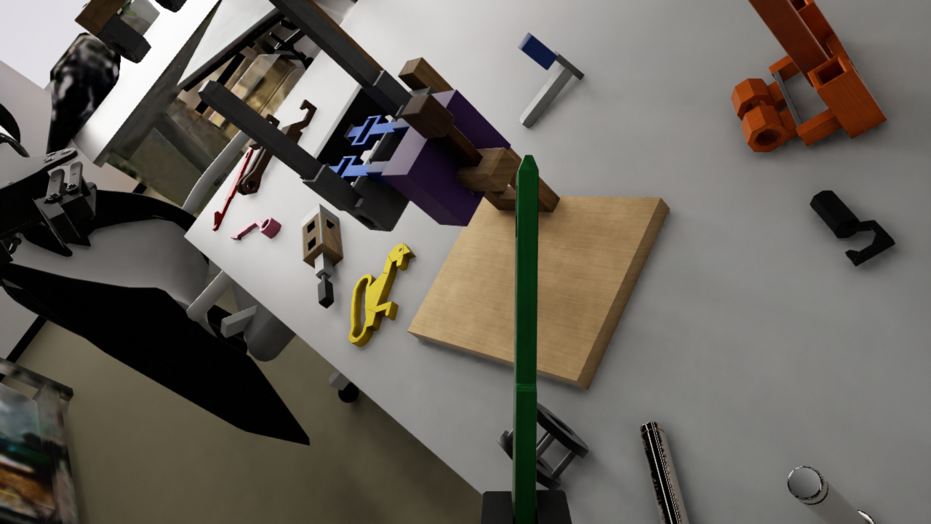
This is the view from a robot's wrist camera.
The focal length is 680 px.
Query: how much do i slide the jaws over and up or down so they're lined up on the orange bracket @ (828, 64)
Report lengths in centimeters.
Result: 16.0 cm to the right, then 9.8 cm up.
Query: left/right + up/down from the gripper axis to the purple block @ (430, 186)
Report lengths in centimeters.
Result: 3.8 cm to the left, then 4.2 cm up.
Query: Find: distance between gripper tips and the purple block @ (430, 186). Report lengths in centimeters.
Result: Approximately 18.9 cm.
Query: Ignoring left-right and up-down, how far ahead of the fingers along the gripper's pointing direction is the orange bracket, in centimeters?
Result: Approximately 21.7 cm.
